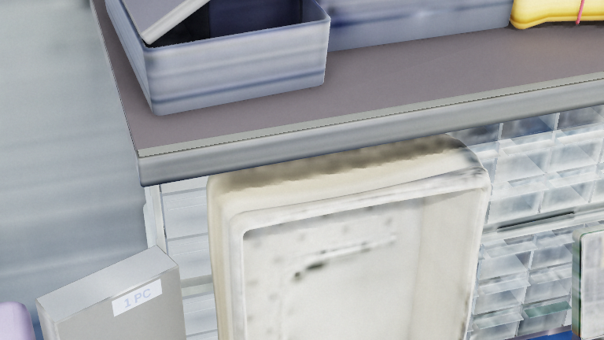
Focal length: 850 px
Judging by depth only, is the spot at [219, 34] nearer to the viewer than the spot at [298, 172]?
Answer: Yes
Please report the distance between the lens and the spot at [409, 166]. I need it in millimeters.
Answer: 784 millimetres
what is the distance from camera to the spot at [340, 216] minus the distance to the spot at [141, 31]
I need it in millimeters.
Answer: 239 millimetres
